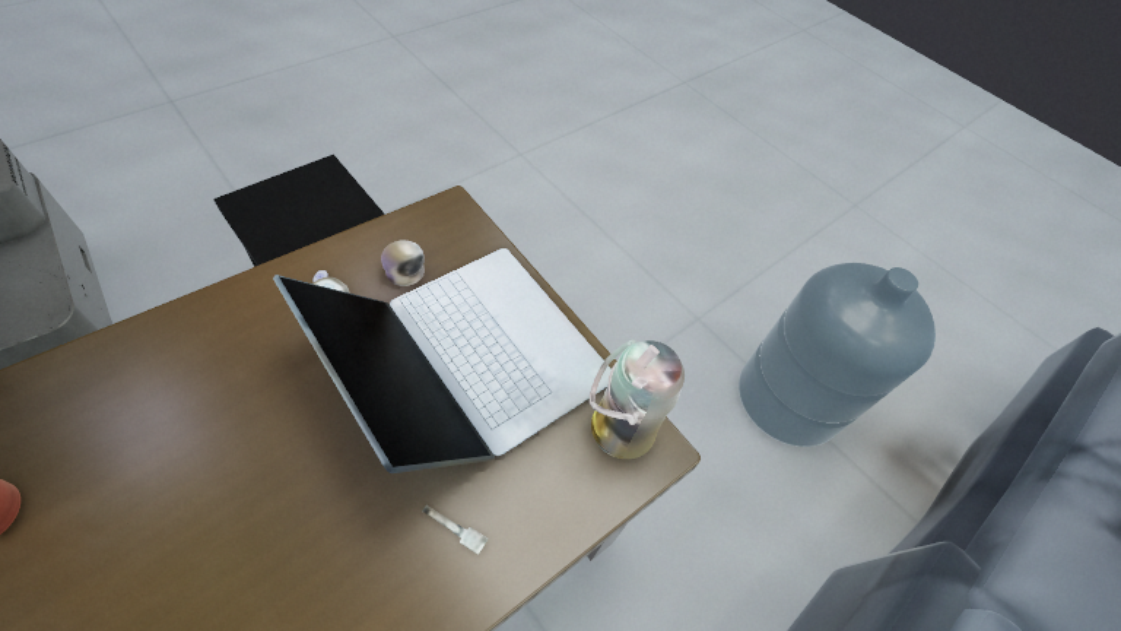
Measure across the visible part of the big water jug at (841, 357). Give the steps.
Real size ≈ 26.9 cm
Edges: (794, 299), (877, 402)
Size in the image = √((877 - 794)² + (402 - 299)²) = 132 px
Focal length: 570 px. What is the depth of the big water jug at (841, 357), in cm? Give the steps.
Depth = focal length × real size / size in the image = 570 × 26.9 / 132 = 116.2 cm
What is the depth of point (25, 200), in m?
1.17
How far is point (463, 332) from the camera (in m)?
0.93
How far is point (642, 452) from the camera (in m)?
0.84
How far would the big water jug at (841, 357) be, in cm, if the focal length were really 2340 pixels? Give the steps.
Depth = focal length × real size / size in the image = 2340 × 26.9 / 132 = 476.9 cm
